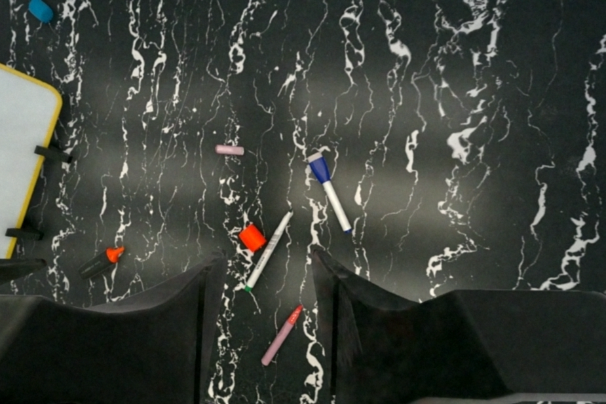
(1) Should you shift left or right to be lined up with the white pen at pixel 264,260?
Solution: left
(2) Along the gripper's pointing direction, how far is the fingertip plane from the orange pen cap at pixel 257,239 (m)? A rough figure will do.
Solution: 0.13 metres
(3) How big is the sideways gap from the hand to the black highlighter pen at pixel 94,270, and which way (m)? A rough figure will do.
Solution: 0.30 metres to the left
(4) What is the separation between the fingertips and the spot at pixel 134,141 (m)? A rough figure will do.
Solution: 0.38 metres
